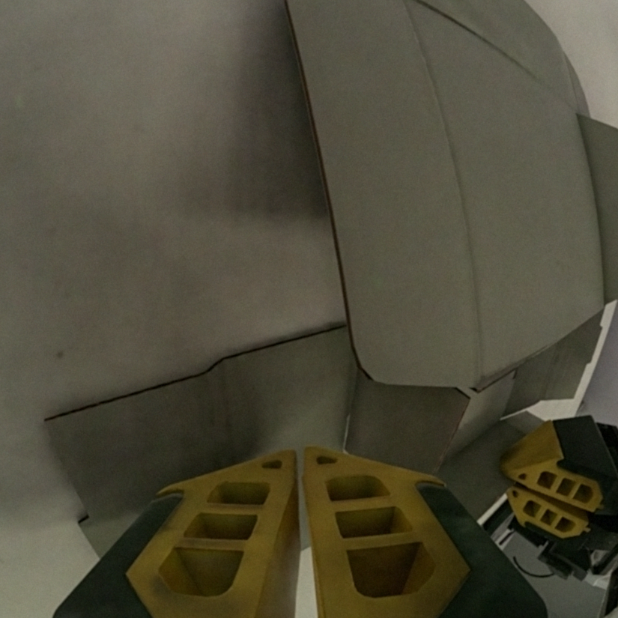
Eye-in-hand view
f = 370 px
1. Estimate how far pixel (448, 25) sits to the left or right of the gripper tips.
right 42 mm
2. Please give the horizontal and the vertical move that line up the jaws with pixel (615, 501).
right 164 mm, down 58 mm
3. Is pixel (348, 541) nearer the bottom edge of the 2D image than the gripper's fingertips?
yes
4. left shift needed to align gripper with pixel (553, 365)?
no
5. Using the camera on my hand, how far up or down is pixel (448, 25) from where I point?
up 117 mm
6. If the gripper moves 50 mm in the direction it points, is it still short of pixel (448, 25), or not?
no
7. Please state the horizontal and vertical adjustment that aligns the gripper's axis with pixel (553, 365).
right 181 mm, down 39 mm
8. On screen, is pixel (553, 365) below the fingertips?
no
